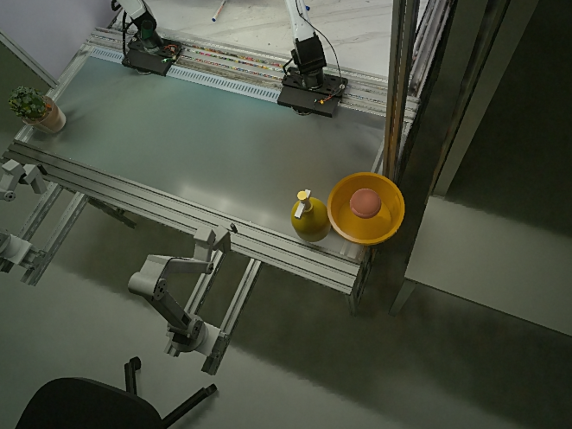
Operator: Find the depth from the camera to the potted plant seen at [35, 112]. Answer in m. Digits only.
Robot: 1.22
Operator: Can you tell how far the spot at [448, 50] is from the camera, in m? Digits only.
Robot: 2.06
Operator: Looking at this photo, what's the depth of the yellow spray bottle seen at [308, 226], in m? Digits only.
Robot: 0.92
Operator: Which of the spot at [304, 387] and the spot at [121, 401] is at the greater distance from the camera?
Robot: spot at [304, 387]
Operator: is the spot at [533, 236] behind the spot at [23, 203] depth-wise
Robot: No
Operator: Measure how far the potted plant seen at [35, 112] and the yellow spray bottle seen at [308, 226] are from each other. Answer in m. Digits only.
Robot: 0.95
